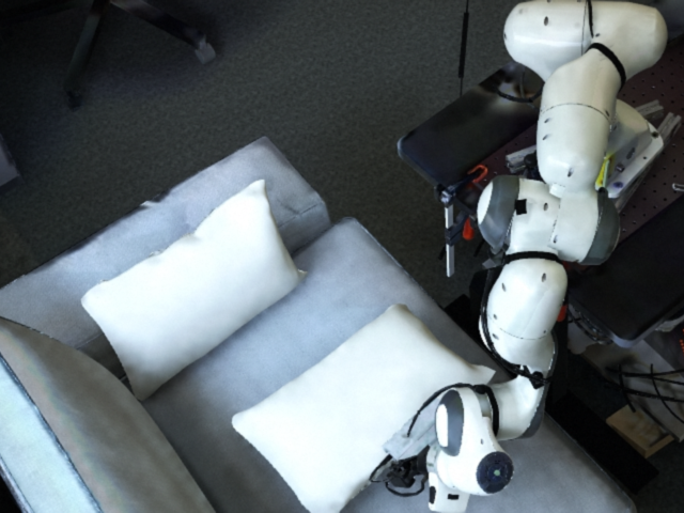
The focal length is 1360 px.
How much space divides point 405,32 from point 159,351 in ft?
4.951

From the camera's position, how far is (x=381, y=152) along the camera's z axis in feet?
11.738

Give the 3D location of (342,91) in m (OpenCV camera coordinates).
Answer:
(0.001, -0.450, 3.721)

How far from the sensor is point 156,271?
2632mm

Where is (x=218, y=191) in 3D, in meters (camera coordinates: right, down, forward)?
(-0.265, -0.139, 2.923)

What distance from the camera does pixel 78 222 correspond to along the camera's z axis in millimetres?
3562

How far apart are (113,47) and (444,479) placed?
6.769 feet

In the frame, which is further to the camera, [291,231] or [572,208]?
[291,231]

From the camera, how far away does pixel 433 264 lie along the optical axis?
334.7 cm

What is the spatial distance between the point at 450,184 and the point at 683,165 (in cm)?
42.4

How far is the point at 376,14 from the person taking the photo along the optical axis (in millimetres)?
3879

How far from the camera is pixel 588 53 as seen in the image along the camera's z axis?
2099 millimetres

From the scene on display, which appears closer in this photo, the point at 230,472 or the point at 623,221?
the point at 623,221

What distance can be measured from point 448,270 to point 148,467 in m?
0.710

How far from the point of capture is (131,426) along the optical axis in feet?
8.147

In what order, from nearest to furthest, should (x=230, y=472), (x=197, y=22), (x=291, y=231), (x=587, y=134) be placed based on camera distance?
(x=587, y=134)
(x=230, y=472)
(x=291, y=231)
(x=197, y=22)

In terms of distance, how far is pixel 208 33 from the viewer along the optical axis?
391.6cm
